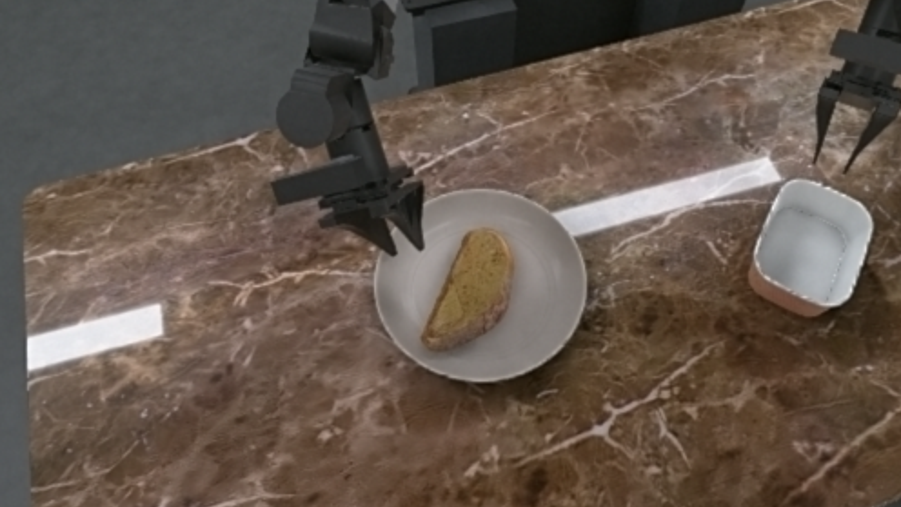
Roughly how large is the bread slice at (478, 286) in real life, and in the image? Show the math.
Actual size ≈ 14.8 cm
Opposite edges: (452, 348), (501, 236)
Size in pixels = √((501 − 452)² + (348 − 236)²) = 122 px
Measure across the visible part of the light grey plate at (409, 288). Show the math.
Actual size ≈ 25.2 cm
Opposite edges: (374, 285), (586, 285)
Size in pixels = 586 − 374 = 212 px
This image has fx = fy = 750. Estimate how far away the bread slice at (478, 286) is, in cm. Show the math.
Depth = focal length × actual size ÷ size in pixels = 750 × 14.8 ÷ 122 = 91.0 cm
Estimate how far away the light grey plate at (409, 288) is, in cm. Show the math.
Depth = focal length × actual size ÷ size in pixels = 750 × 25.2 ÷ 212 = 89.2 cm
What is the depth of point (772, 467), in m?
0.820
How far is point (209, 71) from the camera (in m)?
2.052
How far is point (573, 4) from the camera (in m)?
1.413
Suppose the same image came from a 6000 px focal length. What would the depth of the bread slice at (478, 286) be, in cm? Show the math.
Depth = focal length × actual size ÷ size in pixels = 6000 × 14.8 ÷ 122 = 727.9 cm
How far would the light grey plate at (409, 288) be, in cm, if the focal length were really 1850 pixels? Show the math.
Depth = focal length × actual size ÷ size in pixels = 1850 × 25.2 ÷ 212 = 219.9 cm
